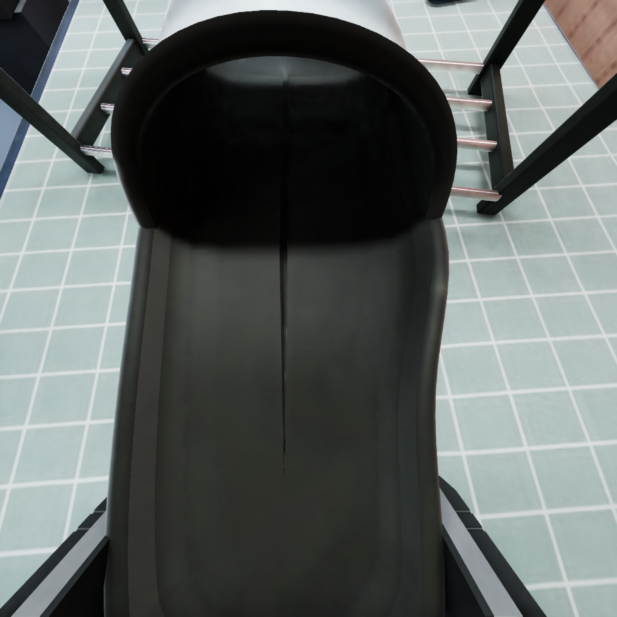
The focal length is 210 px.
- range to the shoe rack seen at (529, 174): 6.4 in.
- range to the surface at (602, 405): 6.3 in.
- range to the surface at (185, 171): 3.2 in.
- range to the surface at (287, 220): 3.3 in.
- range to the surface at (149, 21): 11.7 in.
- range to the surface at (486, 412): 6.3 in.
